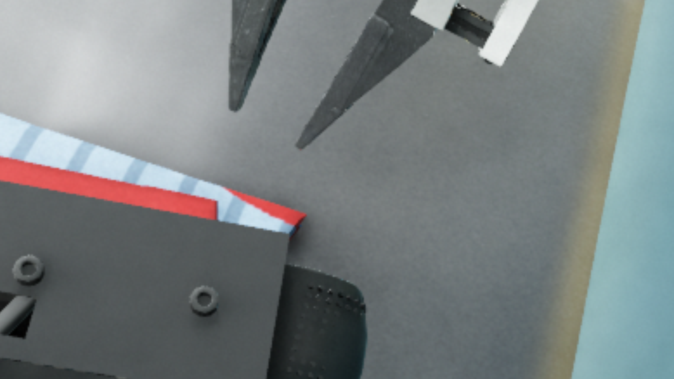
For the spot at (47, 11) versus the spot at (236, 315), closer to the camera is the spot at (236, 315).
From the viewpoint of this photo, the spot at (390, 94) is 560 mm away.
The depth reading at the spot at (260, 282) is 185 mm.
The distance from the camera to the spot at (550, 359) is 480 mm.
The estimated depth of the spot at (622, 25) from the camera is 625 mm.
